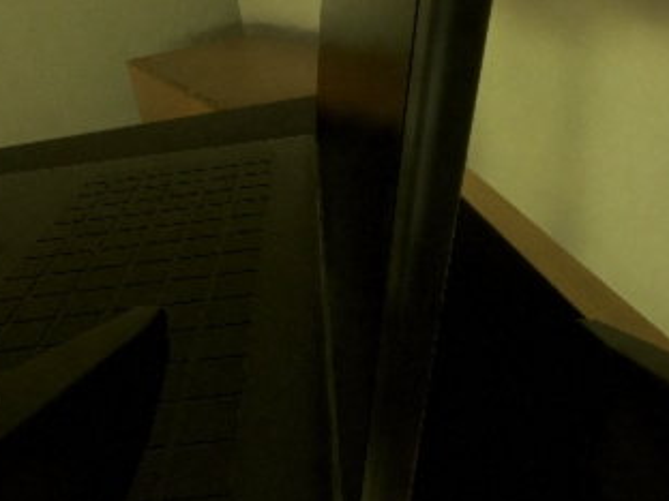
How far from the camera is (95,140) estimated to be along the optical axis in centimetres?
51.9

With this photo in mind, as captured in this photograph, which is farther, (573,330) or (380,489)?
(573,330)

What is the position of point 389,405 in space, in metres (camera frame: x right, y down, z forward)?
(0.006, 0.019, 0.078)

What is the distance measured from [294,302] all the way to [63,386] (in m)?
0.154

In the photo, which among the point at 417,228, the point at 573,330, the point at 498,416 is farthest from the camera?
the point at 498,416

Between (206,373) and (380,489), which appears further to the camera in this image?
(206,373)

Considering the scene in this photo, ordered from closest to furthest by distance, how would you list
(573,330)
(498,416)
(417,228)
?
(417,228) → (573,330) → (498,416)

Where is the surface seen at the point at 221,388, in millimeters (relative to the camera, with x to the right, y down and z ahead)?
(-33, 41, 186)

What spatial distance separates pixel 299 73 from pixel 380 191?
152.5 cm

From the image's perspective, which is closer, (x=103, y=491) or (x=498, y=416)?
(x=103, y=491)

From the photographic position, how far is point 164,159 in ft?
1.305

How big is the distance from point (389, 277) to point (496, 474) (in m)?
0.112

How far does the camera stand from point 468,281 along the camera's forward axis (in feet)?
0.840

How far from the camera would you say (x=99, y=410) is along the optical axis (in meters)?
0.081

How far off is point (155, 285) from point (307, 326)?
0.234 ft

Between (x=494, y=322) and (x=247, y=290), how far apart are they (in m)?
0.089

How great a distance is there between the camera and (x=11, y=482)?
6.2 cm

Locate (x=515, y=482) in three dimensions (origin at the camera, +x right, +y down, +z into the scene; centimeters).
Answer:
(4.6, 5.9, 16.4)

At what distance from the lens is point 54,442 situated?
0.070 metres

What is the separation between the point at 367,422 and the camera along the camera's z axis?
89mm

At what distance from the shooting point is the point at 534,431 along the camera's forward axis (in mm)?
180

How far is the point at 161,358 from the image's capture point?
0.105m
